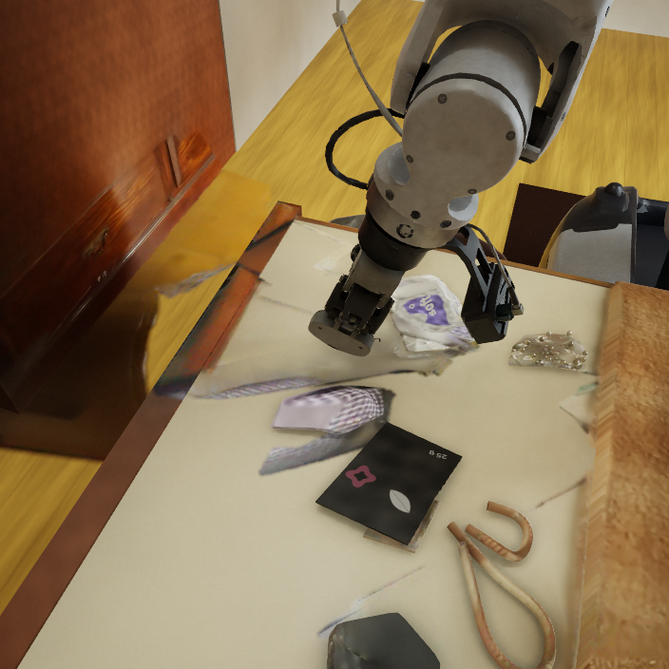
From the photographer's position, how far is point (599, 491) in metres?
0.493

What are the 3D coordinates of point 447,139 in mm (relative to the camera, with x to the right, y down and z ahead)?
(66, -114, 353)

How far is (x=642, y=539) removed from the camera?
1.523 ft

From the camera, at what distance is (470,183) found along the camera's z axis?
372mm

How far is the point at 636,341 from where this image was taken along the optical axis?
59.8 centimetres

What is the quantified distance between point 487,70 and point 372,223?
0.456ft

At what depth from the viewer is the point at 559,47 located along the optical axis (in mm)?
372

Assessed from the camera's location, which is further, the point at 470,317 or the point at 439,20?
the point at 470,317

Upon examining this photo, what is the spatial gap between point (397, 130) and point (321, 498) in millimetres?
290

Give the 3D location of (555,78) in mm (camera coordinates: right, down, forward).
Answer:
(138, -160, 379)

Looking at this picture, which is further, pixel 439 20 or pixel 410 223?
pixel 410 223

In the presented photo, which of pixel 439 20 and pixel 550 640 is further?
pixel 550 640

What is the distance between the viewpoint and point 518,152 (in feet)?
1.164

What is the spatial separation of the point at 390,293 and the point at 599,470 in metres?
0.232

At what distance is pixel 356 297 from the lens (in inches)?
19.28

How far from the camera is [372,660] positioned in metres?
0.402

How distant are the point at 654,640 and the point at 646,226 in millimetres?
1332

